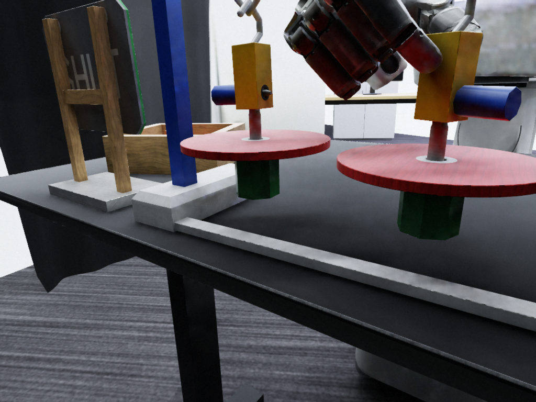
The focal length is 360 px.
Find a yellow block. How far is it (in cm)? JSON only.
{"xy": [256, 67], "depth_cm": 26.9}
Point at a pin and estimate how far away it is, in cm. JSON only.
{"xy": [482, 104], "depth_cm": 19.0}
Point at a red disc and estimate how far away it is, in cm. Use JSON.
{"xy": [407, 163], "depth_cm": 21.8}
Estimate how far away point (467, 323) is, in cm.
19.6
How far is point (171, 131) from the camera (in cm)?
34.2
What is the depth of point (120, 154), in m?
0.395
